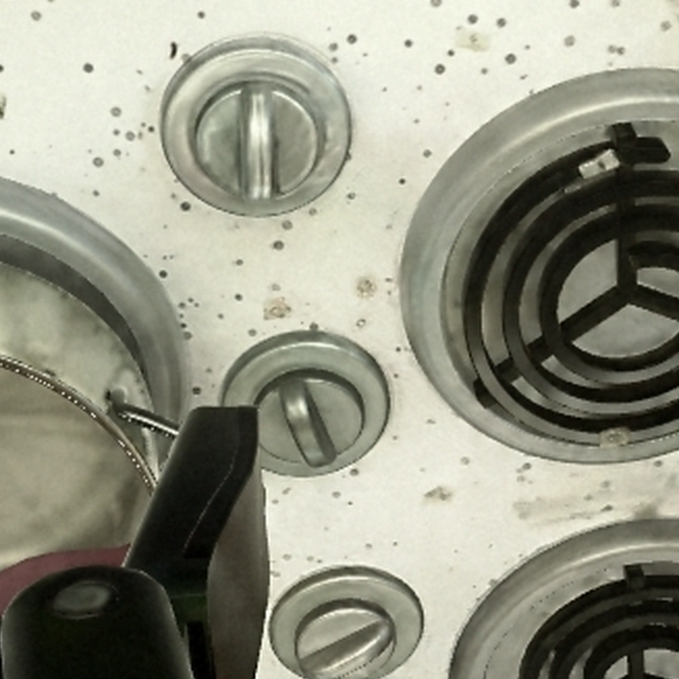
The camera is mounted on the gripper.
Tell me the distance from the camera to the hob knob at [358, 630]. Give it in cm. Reply in plain English.
51.7 centimetres.
Tell me the distance from the camera to point [152, 501]. Give it in cm. Reply in plain English.
13.0 centimetres.
Tell me the distance from the camera to point [13, 547]. Give it in cm. Reply in plain English.
47.6 centimetres.
Tell me the distance from the camera to point [337, 576]. Give it in cm. Reply in plain English.
51.3 centimetres.
